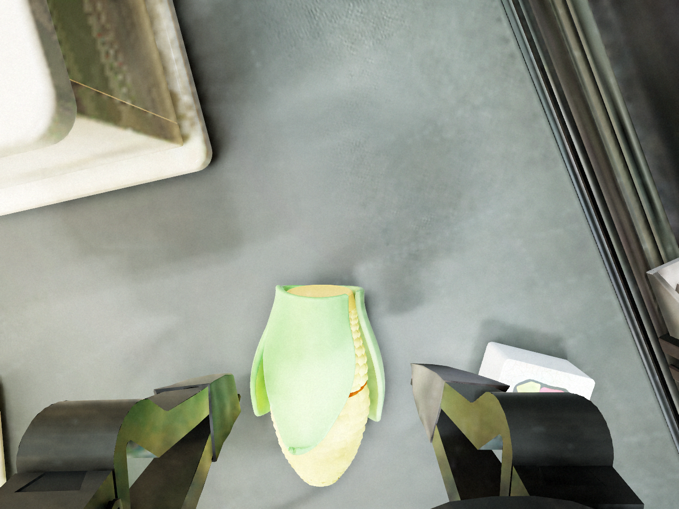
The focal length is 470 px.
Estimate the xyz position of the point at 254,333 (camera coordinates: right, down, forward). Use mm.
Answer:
(-37, 34, 205)

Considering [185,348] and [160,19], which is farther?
[185,348]

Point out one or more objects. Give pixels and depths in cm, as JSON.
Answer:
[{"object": "toy corn cob", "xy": [329, 354], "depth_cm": 16.3}]

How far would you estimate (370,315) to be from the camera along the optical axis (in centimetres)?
20.4

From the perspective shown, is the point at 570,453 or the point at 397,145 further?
the point at 397,145

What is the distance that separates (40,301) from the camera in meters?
0.202

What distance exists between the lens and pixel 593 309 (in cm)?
20.4

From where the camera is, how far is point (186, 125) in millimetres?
180

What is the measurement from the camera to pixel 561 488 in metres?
0.087

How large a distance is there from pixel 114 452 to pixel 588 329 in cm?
18.9

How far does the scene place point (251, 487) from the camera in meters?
0.215

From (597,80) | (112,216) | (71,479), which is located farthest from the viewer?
(112,216)

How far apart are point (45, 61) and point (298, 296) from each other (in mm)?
103

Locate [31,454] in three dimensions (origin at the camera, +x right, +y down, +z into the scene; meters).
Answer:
(-0.062, 0.040, 0.096)

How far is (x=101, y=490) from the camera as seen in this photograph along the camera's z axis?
90 mm

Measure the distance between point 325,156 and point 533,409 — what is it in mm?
129

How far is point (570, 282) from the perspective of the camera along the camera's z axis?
20.2 cm

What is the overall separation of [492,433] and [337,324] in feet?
0.240
